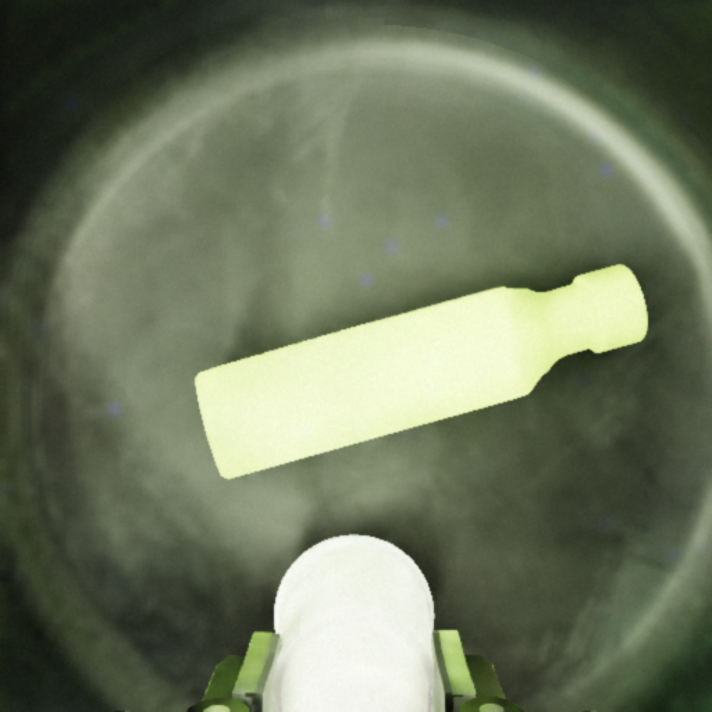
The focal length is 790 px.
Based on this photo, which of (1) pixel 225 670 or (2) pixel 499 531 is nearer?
(1) pixel 225 670

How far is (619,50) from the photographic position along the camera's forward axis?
0.205 metres

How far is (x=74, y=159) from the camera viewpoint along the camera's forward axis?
0.746ft

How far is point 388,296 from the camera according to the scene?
0.236 m

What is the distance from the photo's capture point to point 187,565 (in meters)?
0.242

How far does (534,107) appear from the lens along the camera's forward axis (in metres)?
0.232

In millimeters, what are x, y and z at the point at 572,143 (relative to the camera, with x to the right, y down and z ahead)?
(64, -62, 233)

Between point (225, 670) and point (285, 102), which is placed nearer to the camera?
point (225, 670)

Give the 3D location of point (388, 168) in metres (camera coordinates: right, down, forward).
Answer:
(0.010, -0.055, 0.234)

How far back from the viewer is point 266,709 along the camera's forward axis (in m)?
0.164

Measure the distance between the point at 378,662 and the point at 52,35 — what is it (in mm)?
153

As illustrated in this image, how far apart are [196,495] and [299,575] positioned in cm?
4.5

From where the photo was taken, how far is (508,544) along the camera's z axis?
0.241m

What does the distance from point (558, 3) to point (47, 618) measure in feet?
0.727

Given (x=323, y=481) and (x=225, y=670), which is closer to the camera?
(x=225, y=670)

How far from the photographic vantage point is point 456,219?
0.769 feet

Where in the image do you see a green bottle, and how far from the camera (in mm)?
(341,391), 196 mm

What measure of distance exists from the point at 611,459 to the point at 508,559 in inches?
1.71
